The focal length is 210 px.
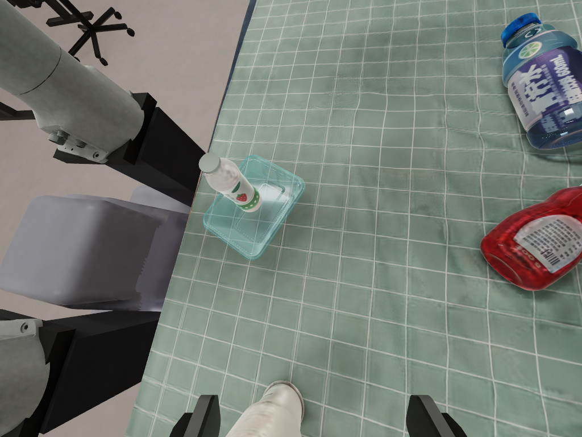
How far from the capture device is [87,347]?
1.279 feet

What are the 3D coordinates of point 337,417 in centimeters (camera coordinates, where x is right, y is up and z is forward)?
(6.0, -25.6, 26.8)

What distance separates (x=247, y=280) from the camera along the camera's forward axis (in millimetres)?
339

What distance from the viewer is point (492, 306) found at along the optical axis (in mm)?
268

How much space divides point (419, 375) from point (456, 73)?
1.583 ft

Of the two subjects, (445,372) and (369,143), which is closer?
(445,372)

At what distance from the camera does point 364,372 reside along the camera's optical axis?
0.28 metres

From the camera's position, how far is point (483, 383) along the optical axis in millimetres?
250

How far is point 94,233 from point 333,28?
65.2cm

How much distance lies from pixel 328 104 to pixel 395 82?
0.13m

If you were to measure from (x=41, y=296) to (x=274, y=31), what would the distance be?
718mm

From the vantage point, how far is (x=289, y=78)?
438mm

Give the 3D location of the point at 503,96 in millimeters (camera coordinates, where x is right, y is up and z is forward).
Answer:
(346, 199, 339)

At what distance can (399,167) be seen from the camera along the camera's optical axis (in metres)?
0.34

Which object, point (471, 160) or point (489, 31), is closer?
point (471, 160)

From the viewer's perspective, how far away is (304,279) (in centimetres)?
32.2

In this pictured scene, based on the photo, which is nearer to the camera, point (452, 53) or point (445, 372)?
point (445, 372)
